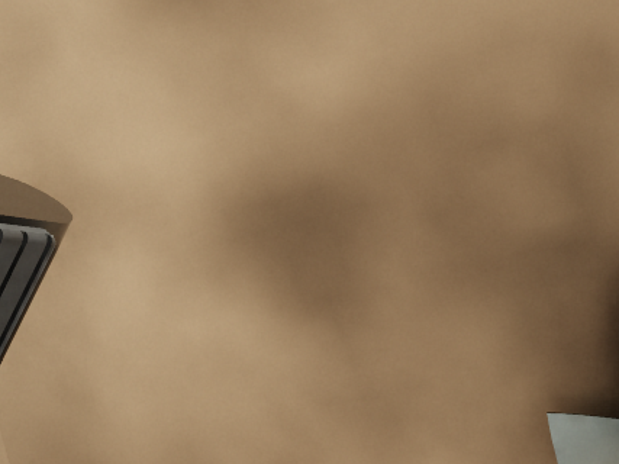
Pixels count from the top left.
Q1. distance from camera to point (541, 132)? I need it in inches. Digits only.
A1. 6.0

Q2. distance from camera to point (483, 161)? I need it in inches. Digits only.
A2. 6.2

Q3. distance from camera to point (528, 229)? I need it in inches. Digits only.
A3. 6.2

